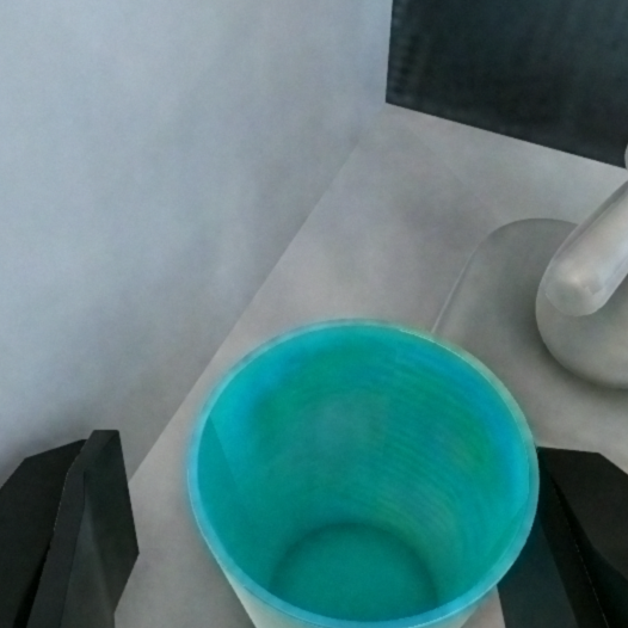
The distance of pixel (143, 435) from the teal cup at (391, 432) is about 5.0 centimetres.
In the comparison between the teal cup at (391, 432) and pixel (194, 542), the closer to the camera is the teal cup at (391, 432).
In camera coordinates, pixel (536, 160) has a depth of 20.2 centimetres.
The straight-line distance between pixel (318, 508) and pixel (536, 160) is 11.1 centimetres.
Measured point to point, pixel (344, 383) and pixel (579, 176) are 11.2 centimetres apart.
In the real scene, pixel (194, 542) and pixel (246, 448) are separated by 3.8 centimetres, point to point.
